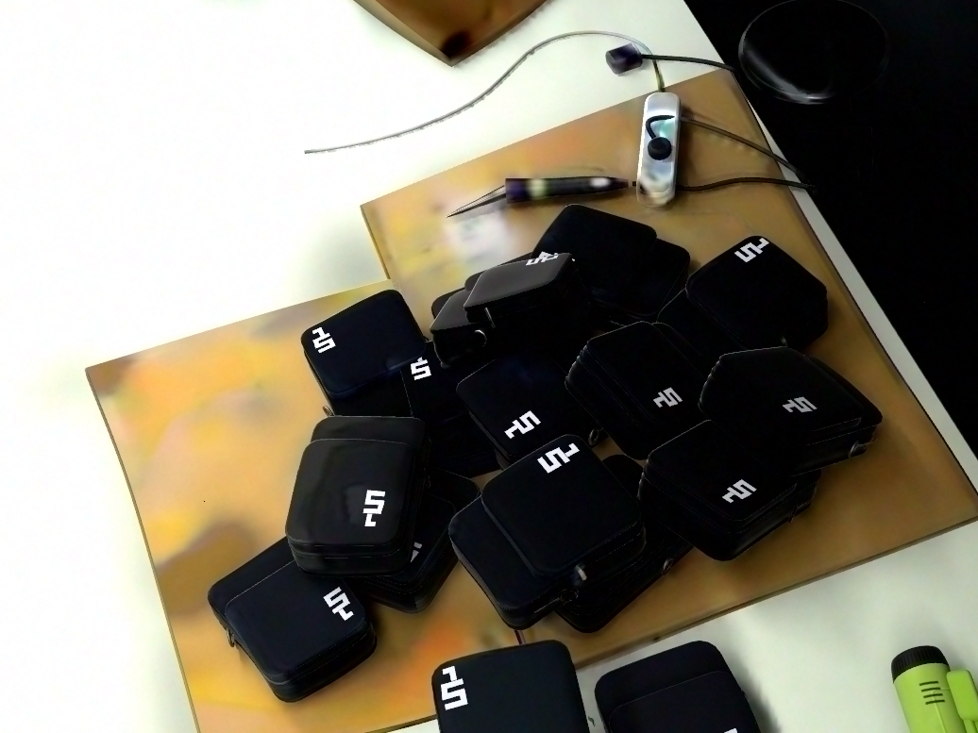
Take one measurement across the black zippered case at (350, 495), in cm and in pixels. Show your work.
Actual size ≈ 13.8 cm
Opposite edges: (292, 492), (420, 500)
Size in the image = √((420 − 292)² + (500 − 492)²) = 128 px
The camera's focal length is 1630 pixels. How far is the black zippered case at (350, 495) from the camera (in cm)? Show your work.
Distance = focal length × actual size ÷ size in the image = 1630 × 13.8 ÷ 128 = 175.7 cm
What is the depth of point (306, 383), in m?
2.02
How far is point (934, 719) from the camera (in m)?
1.61
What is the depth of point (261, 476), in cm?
193.5
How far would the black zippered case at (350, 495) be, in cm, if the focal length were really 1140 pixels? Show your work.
Distance = focal length × actual size ÷ size in the image = 1140 × 13.8 ÷ 128 = 122.9 cm
